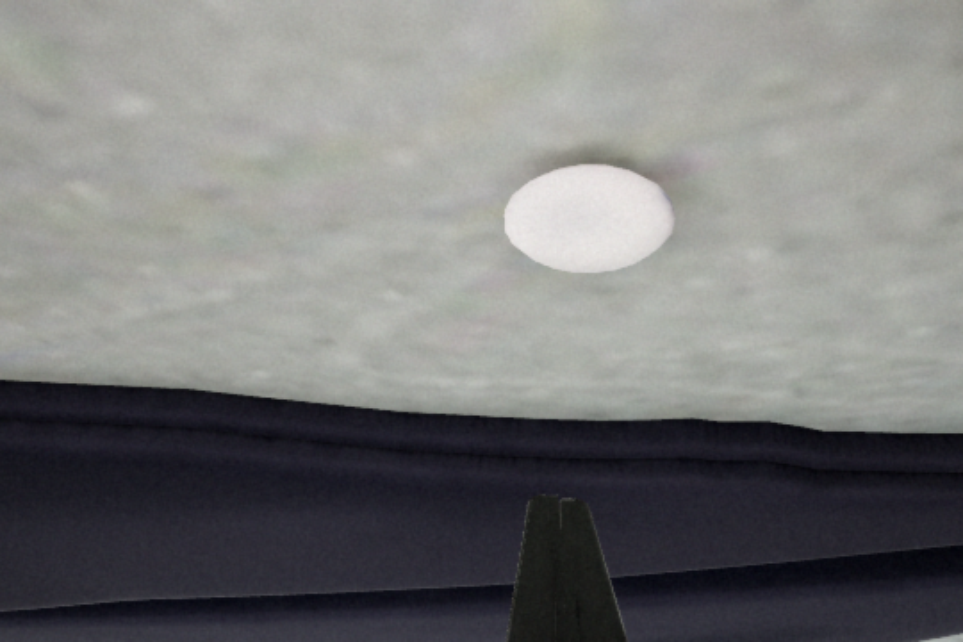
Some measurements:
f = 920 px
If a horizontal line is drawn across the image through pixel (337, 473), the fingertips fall below it.
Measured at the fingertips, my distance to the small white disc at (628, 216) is 4.4 centimeters.
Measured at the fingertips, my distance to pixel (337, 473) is 6.8 centimeters.
